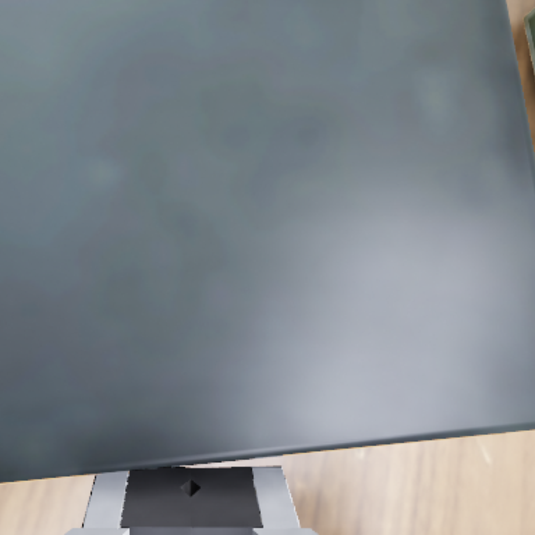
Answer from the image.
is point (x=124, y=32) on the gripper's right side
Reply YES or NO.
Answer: NO.
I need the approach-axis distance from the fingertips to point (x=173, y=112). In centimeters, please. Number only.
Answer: 0.8
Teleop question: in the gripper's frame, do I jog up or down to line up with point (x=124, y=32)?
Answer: up
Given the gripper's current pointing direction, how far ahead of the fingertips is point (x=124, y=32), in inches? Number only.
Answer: 0.5
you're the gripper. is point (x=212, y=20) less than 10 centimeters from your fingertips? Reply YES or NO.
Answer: YES.
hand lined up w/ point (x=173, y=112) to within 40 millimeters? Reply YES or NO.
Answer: NO.
